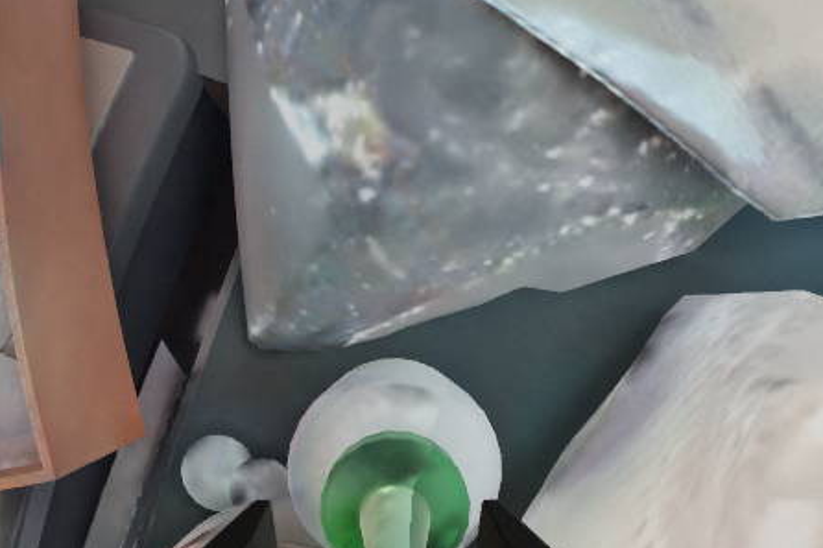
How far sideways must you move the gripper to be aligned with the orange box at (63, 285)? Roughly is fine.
Lining my fingers up with the orange box at (63, 285) takes a sideways move of 4 inches left.

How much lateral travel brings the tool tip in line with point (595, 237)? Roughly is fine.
Compared with the fingertips, point (595, 237) sits off to the side by 3 inches right.

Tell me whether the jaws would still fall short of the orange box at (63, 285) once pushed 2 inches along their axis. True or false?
True.

